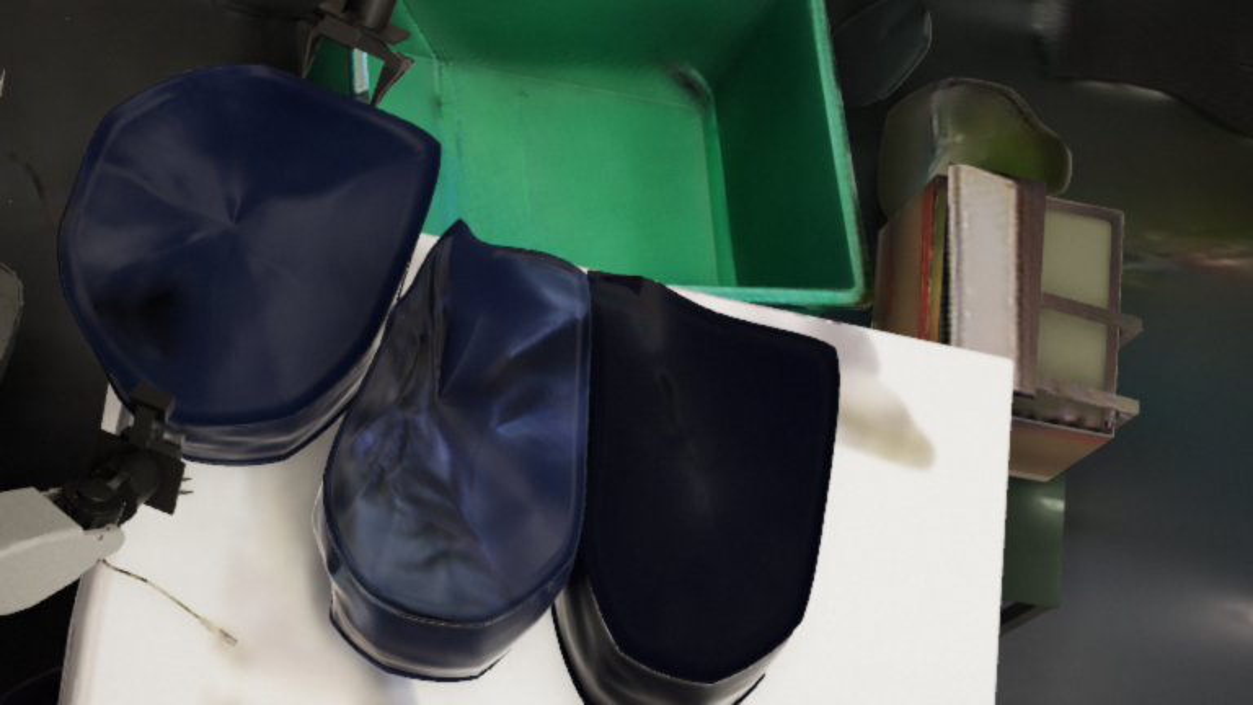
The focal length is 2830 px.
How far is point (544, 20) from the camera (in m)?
4.182
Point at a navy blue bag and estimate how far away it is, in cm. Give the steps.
Position in the image: (491, 407)
Opposite edges: (403, 677), (525, 248)
Apparent size = √((525 − 403)² + (677 − 248)²) = 446 px
True size ≈ 50.6 cm
Distance = focal length × true size ÷ apparent size = 2830 × 50.6 ÷ 446 = 321.1 cm
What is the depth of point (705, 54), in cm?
428.8
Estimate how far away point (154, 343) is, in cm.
315.5
